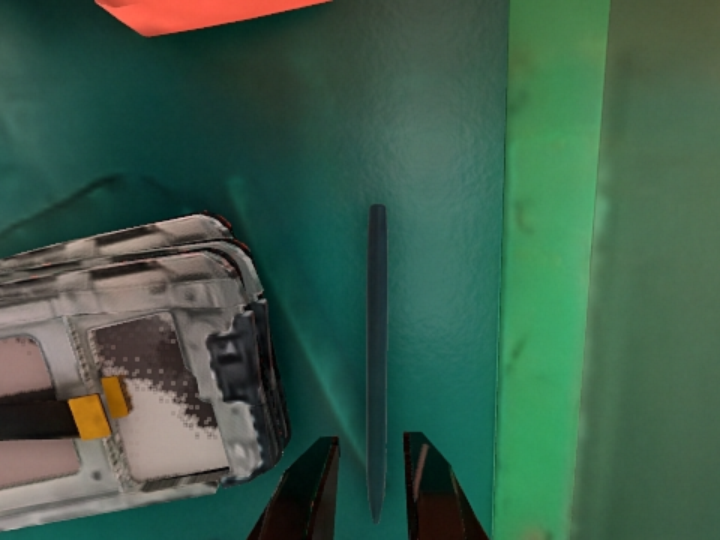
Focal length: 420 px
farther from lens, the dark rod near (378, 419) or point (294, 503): the dark rod near (378, 419)
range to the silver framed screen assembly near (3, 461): 13.0 centimeters
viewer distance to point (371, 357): 13.4 centimeters
